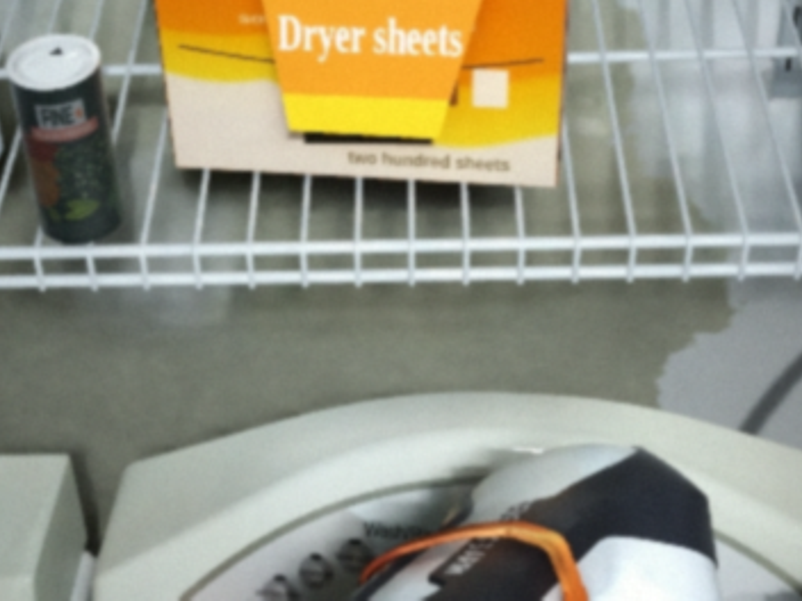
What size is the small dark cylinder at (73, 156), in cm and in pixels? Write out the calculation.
True size ≈ 9.8 cm
Opposite edges: (47, 36), (91, 240)
Apparent size = √((91 - 47)² + (240 - 36)²) = 209 px
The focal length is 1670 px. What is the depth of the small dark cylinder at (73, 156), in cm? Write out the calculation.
Distance from the camera = focal length · true size / apparent size = 1670 · 9.8 / 209 = 78.3 cm
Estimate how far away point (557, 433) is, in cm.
87.0
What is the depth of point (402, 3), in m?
0.729
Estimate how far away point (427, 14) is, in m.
0.728
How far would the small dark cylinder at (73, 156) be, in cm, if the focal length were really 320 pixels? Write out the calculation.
Distance from the camera = focal length · true size / apparent size = 320 · 9.8 / 209 = 15.0 cm
